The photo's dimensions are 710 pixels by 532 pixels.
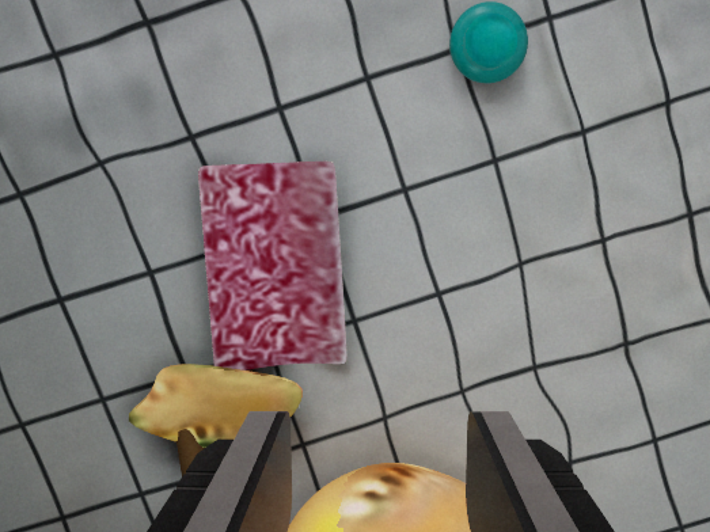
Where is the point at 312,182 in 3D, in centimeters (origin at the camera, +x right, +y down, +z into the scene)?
(-1.7, -3.4, 23.1)

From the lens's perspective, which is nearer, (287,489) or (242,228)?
(287,489)

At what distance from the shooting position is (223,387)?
0.237 meters

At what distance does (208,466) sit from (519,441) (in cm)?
5.0

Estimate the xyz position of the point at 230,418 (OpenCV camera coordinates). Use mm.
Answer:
(-52, 63, 239)

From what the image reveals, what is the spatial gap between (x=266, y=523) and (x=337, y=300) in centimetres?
15.5

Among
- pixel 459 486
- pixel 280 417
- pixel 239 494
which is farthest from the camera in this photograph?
pixel 459 486

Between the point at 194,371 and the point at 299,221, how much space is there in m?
0.075

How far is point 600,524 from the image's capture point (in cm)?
7.6

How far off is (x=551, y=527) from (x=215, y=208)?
18.7 centimetres

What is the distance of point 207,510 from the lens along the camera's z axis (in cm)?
7.4

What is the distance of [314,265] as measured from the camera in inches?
9.39

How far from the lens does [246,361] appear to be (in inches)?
9.60

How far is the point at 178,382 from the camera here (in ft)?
0.781

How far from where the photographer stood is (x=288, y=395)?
0.780 feet

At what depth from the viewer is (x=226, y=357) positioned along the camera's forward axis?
0.789ft

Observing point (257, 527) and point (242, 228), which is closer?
point (257, 527)
